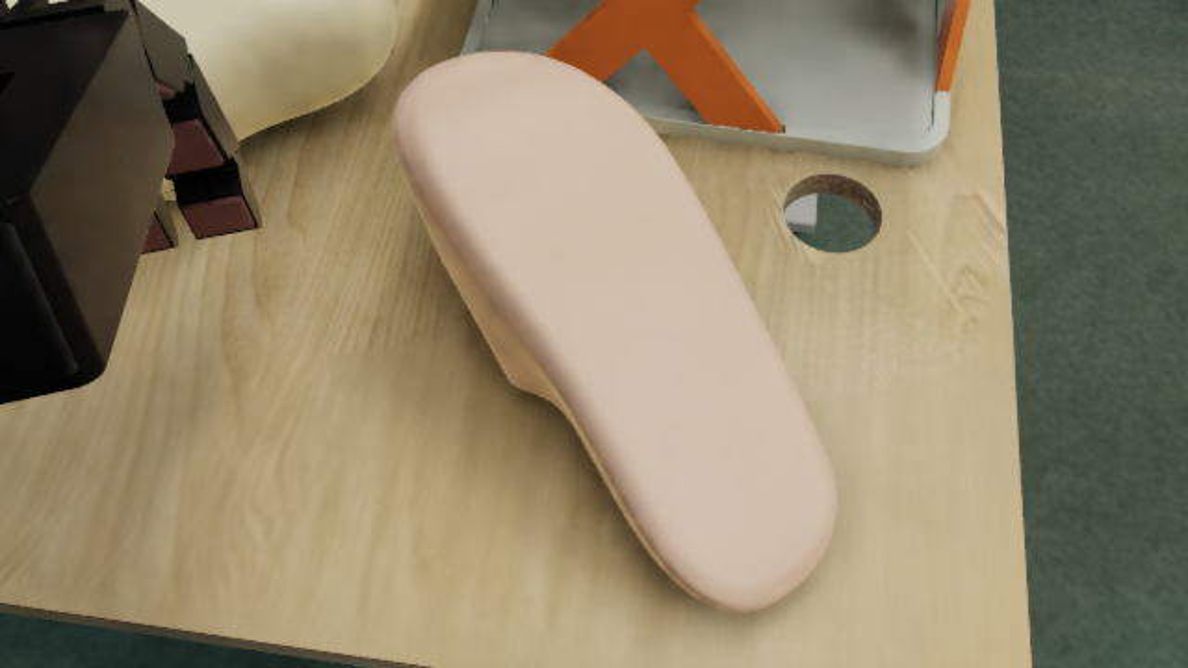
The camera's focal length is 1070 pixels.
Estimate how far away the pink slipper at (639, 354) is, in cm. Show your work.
True span ≈ 25.5 cm
Endpoints: (471, 54), (777, 599)
Apparent span = sqrt((777 - 471)^2 + (599 - 54)^2) = 625 px
Depth = focal length * true span / apparent span = 1070 * 25.5 / 625 = 43.7 cm
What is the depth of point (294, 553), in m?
0.453
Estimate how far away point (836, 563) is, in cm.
45.0
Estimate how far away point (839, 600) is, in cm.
44.2
